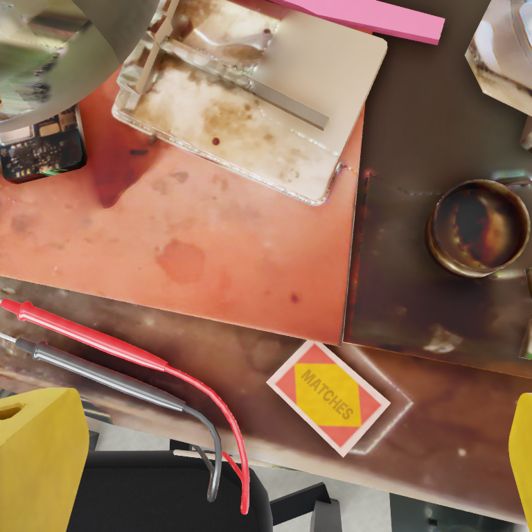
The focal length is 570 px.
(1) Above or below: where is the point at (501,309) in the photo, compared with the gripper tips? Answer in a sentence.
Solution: The point at (501,309) appears above the gripper tips in the photo.
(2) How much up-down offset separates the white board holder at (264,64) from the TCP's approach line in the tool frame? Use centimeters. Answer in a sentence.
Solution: Nudge it 1.0 centimeters up.
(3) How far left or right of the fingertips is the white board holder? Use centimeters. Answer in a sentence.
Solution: That's 1.7 centimeters to the left.
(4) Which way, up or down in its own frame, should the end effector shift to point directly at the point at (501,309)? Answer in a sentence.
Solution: To aim directly at the point at (501,309), the end effector must shift, in its own frame, down.
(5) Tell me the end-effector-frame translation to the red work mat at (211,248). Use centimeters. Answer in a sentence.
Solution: The gripper should go 4.1 centimeters to the left, 6.8 centimeters down and 18.1 centimeters forward.
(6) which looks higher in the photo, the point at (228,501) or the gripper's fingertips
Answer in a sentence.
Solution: In the photo, the gripper's fingertips appear higher than the point at (228,501).
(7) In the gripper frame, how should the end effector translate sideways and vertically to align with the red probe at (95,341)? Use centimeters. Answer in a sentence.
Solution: In the gripper frame, pointing the fingers straight at the red probe at (95,341) calls for a shift of 10.2 centimeters to the left and 11.6 centimeters down.
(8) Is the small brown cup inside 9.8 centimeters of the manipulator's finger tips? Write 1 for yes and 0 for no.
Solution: 0
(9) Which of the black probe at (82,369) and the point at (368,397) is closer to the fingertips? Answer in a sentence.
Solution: The point at (368,397) is the nearer one.
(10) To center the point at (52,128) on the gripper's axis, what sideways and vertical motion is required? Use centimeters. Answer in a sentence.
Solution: To line the gripper up with the point at (52,128) in its own frame, it should move 12.7 centimeters to the left and 2.0 centimeters down.
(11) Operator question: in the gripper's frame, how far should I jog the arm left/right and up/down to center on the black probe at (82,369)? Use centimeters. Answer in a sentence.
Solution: To line the gripper up with the black probe at (82,369) in its own frame, it should move 10.8 centimeters to the left and 12.8 centimeters down.
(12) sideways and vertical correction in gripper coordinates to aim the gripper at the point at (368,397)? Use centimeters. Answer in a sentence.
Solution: The in-plane displacement from the gripper axis to the point at (368,397) amounts to 3.8 centimeters to the right and 12.5 centimeters down.
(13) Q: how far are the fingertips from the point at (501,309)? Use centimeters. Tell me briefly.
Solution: About 20.8 centimeters straight-line.
